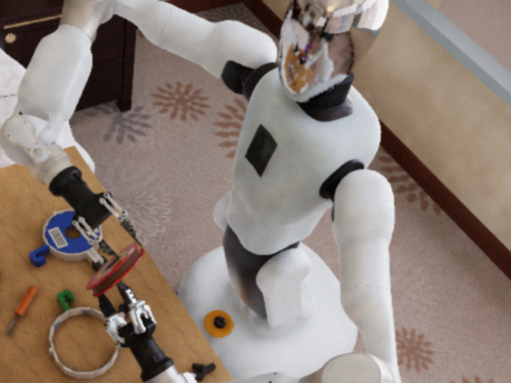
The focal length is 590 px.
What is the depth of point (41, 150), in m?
1.07
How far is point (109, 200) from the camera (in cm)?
110.1
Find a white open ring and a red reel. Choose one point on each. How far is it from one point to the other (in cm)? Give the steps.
White open ring: pixel (61, 295), depth: about 133.9 cm
Red reel: pixel (112, 278), depth: about 104.2 cm
Gap in the image plane: about 18.0 cm
Depth gap = 133.9 - 104.2 = 29.7 cm
Total distance = sqrt(gap in the image plane^2 + depth gap^2) = sqrt(18.0^2 + 29.7^2) = 34.7 cm
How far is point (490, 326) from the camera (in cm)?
240.9
